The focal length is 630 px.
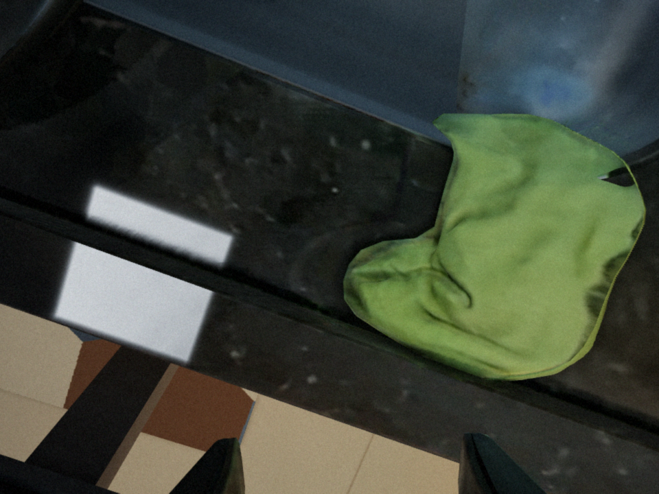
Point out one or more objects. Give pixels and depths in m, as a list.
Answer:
- green cloth (539, 200): 0.301 m

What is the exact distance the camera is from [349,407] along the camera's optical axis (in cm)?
32.3

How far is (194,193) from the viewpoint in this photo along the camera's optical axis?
31.2 cm

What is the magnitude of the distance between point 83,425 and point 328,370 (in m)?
0.19

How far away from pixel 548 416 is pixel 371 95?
0.22 m

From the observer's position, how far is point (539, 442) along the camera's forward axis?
0.33 meters

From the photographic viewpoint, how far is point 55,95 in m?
0.30

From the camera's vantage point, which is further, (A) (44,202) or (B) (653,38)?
(B) (653,38)

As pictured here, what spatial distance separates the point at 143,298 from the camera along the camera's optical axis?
31.0cm

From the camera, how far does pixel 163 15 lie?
395mm

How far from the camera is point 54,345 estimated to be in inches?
52.60

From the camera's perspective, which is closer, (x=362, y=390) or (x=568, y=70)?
(x=362, y=390)

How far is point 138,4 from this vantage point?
1.285 feet

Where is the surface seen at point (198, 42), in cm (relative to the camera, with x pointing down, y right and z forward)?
(-11.0, -7.0, 33.9)

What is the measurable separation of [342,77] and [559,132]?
0.517 feet

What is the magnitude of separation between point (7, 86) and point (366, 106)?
0.18 metres

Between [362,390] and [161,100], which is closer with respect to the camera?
[161,100]

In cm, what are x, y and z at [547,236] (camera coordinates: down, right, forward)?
(-0.5, 10.7, 30.5)
